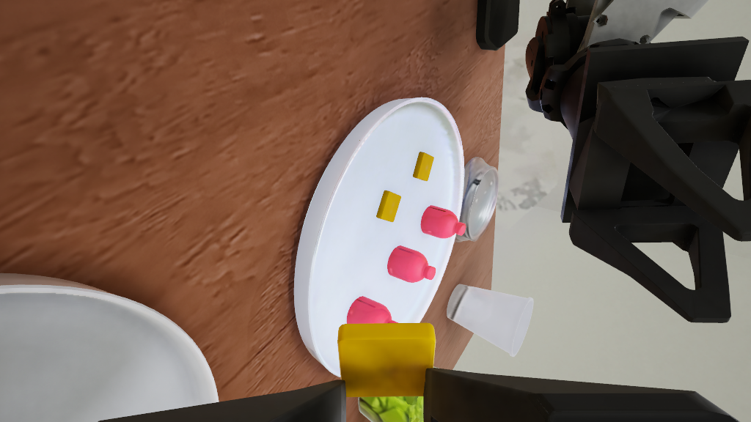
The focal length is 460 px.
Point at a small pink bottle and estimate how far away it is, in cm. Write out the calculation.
Location: (415, 266)
Edge pixels: (388, 257), (434, 275)
Span in pixels = √((434 - 388)² + (275 - 257)²) = 49 px
True span ≈ 4.2 cm
Distance = focal length · true span / span in pixels = 460 · 4.2 / 49 = 39.4 cm
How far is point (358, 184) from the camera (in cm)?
32.6
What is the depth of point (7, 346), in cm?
16.4
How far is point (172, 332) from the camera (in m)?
0.207
